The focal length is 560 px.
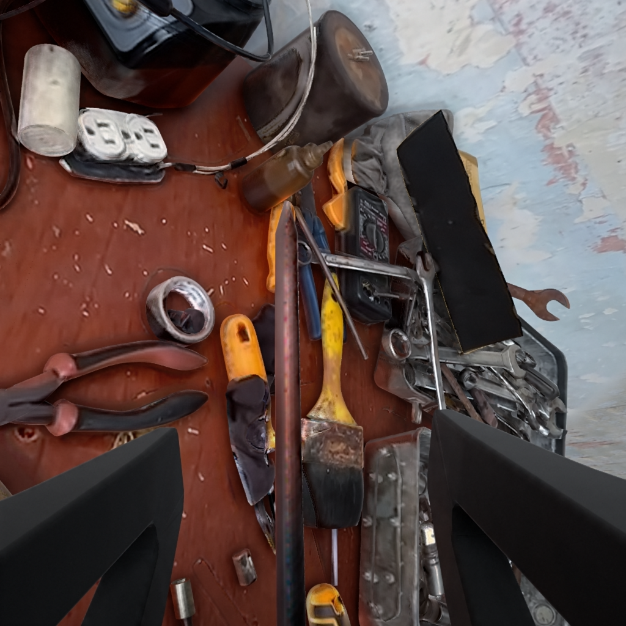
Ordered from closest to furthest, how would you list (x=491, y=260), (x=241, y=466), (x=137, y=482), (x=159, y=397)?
(x=137, y=482)
(x=159, y=397)
(x=241, y=466)
(x=491, y=260)

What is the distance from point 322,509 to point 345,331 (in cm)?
16.1

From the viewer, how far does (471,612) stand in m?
0.066

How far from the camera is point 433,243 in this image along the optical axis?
53.7 centimetres

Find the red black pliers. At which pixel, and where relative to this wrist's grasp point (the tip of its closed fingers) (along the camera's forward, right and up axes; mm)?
(25, 395), offset (190, -140, -19)

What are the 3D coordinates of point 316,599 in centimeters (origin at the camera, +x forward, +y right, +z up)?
(38.3, 0.3, -19.5)

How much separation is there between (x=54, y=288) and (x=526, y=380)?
526 millimetres

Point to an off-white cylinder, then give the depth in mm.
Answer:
(60,118), 316 mm

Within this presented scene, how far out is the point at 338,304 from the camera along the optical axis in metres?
0.501

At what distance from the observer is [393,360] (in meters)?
0.523

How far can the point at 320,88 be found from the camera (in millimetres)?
464

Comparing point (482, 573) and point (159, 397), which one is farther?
point (159, 397)

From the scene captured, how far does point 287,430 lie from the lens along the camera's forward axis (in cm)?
9.4

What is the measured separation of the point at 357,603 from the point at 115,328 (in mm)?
286

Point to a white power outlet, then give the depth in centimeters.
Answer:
[106,158], 34.7 centimeters

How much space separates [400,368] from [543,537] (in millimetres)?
468

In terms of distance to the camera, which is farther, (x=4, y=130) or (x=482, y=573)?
(x=4, y=130)

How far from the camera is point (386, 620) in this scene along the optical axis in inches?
16.15

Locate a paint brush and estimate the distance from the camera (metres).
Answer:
(340, 506), 0.435 metres

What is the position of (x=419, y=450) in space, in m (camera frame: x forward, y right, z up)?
(0.459, 0.087, -0.113)

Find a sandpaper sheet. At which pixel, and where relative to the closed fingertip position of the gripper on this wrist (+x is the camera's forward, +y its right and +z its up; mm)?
(456,235), offset (424, 132, 93)

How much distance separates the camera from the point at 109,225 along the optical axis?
14.15 inches
